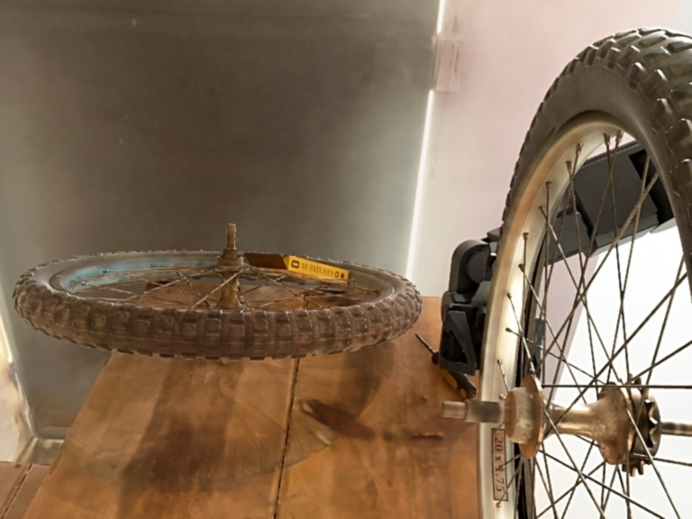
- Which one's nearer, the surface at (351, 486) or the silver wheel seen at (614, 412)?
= silver wheel seen at (614, 412)
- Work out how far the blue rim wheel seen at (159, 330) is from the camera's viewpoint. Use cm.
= 59.5
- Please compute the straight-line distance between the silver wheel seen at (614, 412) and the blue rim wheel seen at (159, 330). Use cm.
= 38.7
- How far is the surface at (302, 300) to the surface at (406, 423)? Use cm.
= 29.1
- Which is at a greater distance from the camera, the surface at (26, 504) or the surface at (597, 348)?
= surface at (597, 348)
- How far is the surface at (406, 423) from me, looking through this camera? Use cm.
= 77.9
